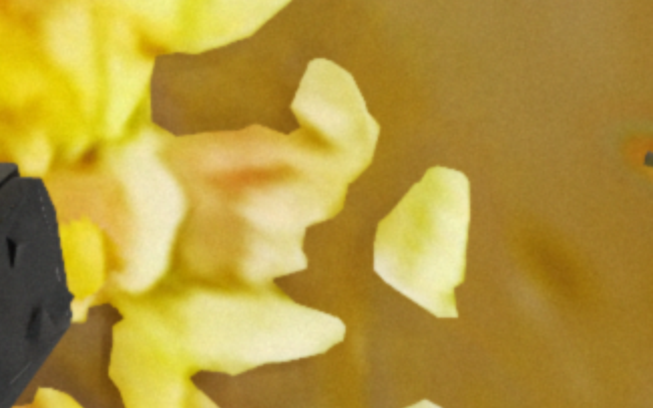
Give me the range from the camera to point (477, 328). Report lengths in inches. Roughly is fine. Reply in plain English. The depth of point (477, 328) is 7 inches.
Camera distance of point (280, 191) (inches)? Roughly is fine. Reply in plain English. The range from the camera to point (280, 191) is 7 inches.
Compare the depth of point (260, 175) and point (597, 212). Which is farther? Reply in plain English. As for point (260, 175) and point (597, 212), the farther away is point (260, 175).
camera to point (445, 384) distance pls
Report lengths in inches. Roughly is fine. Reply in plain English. From the lens, point (445, 384) is about 7 inches away.
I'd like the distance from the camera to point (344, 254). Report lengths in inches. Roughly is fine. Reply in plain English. The range from the camera to point (344, 254) is 7 inches.
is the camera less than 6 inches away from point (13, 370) yep
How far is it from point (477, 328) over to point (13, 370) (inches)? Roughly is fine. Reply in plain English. Going straight from point (477, 328) to point (13, 370) covers 5 inches.
